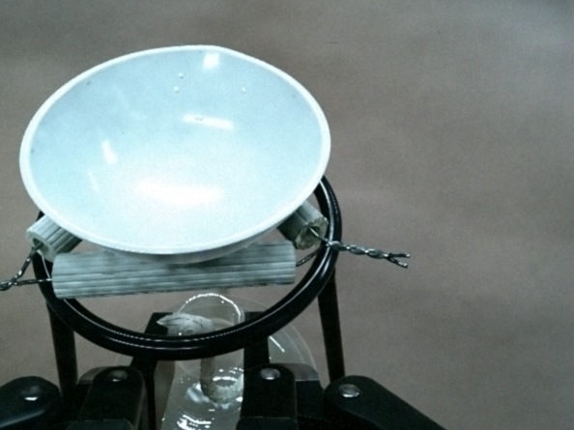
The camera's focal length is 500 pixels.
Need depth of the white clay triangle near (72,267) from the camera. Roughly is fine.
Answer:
about 11 cm
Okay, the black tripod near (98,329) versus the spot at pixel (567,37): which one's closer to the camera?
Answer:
the black tripod near (98,329)
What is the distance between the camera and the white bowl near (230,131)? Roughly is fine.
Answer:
about 13 cm
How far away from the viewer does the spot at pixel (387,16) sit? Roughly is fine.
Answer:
about 50 cm
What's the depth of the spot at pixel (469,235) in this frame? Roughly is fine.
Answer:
about 31 cm
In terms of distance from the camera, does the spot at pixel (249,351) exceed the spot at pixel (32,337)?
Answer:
no
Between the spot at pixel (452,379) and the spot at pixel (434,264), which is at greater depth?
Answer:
the spot at pixel (434,264)
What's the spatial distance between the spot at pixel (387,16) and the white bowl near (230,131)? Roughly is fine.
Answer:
about 42 cm
